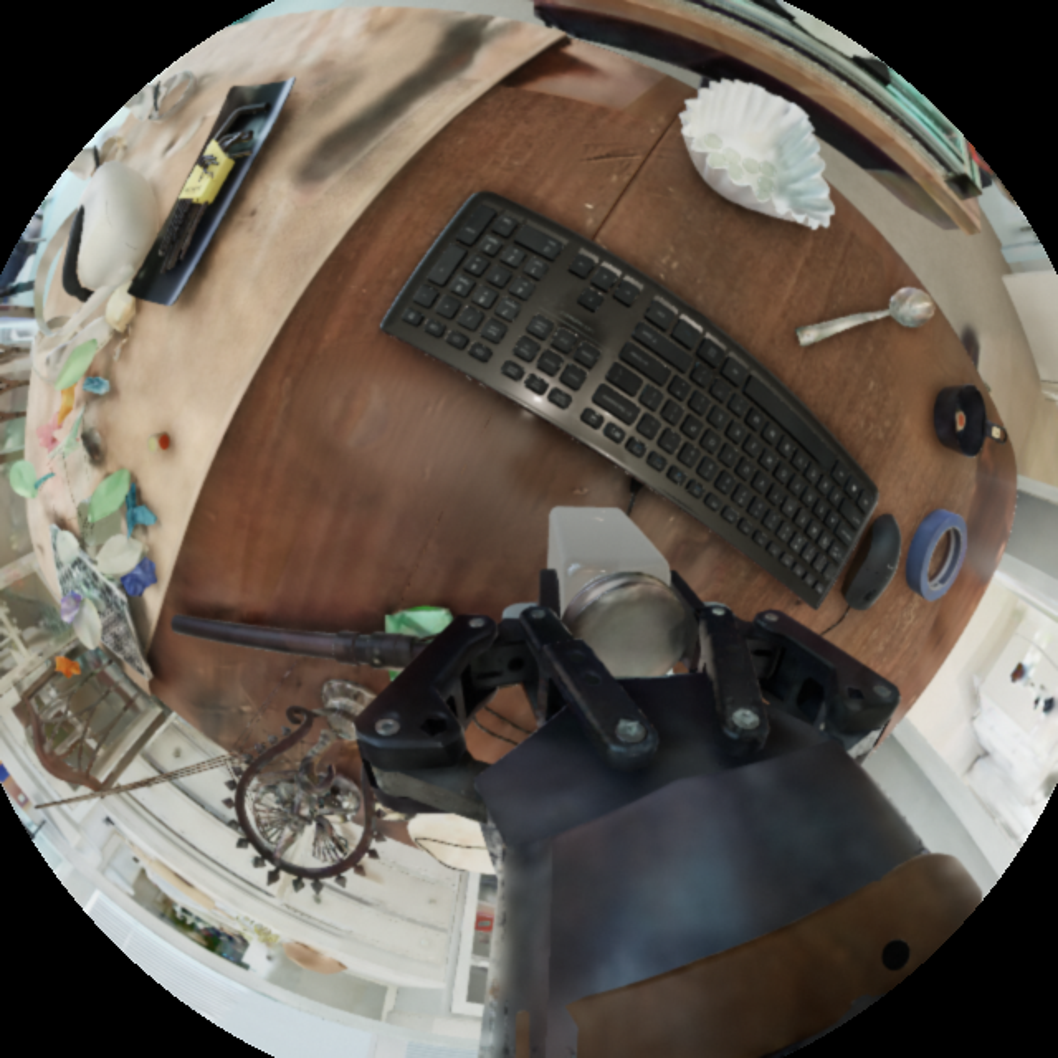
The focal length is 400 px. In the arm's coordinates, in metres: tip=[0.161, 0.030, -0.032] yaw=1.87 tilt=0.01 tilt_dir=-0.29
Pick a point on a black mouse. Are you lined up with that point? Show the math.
Black mouse: at (880, 548)
Going straight down, the gripper lands at: (590, 541)
Error right in the picture ≈ 0.313 m
Error up in the picture ≈ -0.026 m
Picture right, in the arm's axes = (cos(yaw), sin(yaw)) = (cos(1.87), sin(1.87)) = (-0.295, 0.956)
Picture up, in the arm's axes = (-sin(yaw), cos(yaw)) = (-0.956, -0.295)
Move = error right · picture right + error up · picture up = 0.313 · (-0.295, 0.956) + (-0.026) · (-0.956, -0.295) = (-0.067, 0.307) m
Target = tip + move = (0.161, 0.030) + (-0.067, 0.307) = (0.094, 0.337) m
Distance to move = √((-0.067)² + 0.307²) = 0.314 m
Lined up (within 0.02 m)? 0.314 ≥ 0.02, so no
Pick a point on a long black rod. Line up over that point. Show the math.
Long black rod: at (392, 657)
Going straight down, the gripper lands at: (590, 541)
Error right in the picture ≈ -0.145 m
Error up in the picture ≈ -0.115 m
Picture right, in the arm's axes = (cos(yaw), sin(yaw)) = (cos(1.87), sin(1.87)) = (-0.295, 0.956)
Picture up, in the arm's axes = (-sin(yaw), cos(yaw)) = (-0.956, -0.295)
Move = error right · picture right + error up · picture up = -0.145 · (-0.295, 0.956) + (-0.115) · (-0.956, -0.295) = (0.153, -0.105) m
Target = tip + move = (0.161, 0.030) + (0.153, -0.105) = (0.314, -0.075) m
Distance to move = √(0.153² + (-0.105)²) = 0.186 m
Lined up before the move (within 0.02 m)? 0.186 ≥ 0.02, so no
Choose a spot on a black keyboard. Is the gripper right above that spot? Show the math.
Black keyboard: at (458, 308)
Going straight down, the gripper lands at: (590, 541)
Error right in the picture ≈ -0.088 m
Error up in the picture ≈ 0.148 m
Picture right, in the arm's axes = (cos(yaw), sin(yaw)) = (cos(1.87), sin(1.87)) = (-0.295, 0.956)
Picture up, in the arm's axes = (-sin(yaw), cos(yaw)) = (-0.956, -0.295)
Move = error right · picture right + error up · picture up = -0.088 · (-0.295, 0.956) + 0.148 · (-0.956, -0.295) = (-0.116, -0.128) m
Target = tip + move = (0.161, 0.030) + (-0.116, -0.128) = (0.045, -0.098) m
Distance to move = √((-0.116)² + (-0.128)²) = 0.173 m
Lined up (within 0.02 m)? 0.173 ≥ 0.02, so no
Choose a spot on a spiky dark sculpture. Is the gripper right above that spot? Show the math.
Spiky dark sculpture: at (305, 797)
Going straight down, the gripper lands at: (590, 541)
Error right in the picture ≈ -0.216 m
Error up in the picture ≈ -0.211 m
Picture right, in the arm's axes = (cos(yaw), sin(yaw)) = (cos(1.87), sin(1.87)) = (-0.295, 0.956)
Picture up, in the arm's axes = (-sin(yaw), cos(yaw)) = (-0.956, -0.295)
Move = error right · picture right + error up · picture up = -0.216 · (-0.295, 0.956) + (-0.211) · (-0.956, -0.295) = (0.265, -0.144) m
Target = tip + move = (0.161, 0.030) + (0.265, -0.144) = (0.426, -0.114) m
Distance to move = √(0.265² + (-0.144)²) = 0.302 m
Lined up (within 0.02 m)? 0.302 ≥ 0.02, so no
